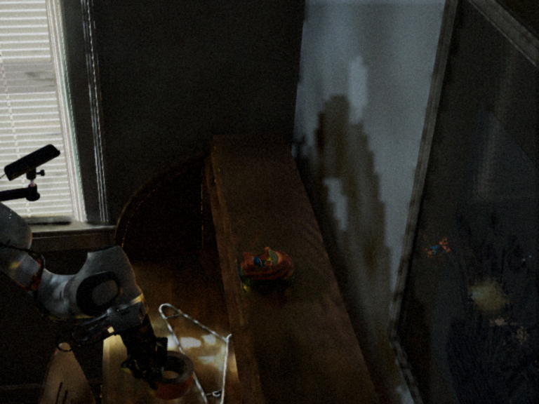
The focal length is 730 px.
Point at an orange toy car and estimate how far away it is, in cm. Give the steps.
Location: (250, 265)
Endpoints: (238, 272), (293, 267)
Size in pixels = √((293 − 238)² + (272 − 267)²) = 55 px
Actual size ≈ 12.4 cm
Depth = focal length × actual size / size in pixels = 730 × 12.4 / 55 = 164.6 cm
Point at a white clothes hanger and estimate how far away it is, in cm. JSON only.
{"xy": [224, 373], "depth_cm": 194.7}
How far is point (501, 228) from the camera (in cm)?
88.9
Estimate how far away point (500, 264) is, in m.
0.90
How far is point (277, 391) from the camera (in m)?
1.38
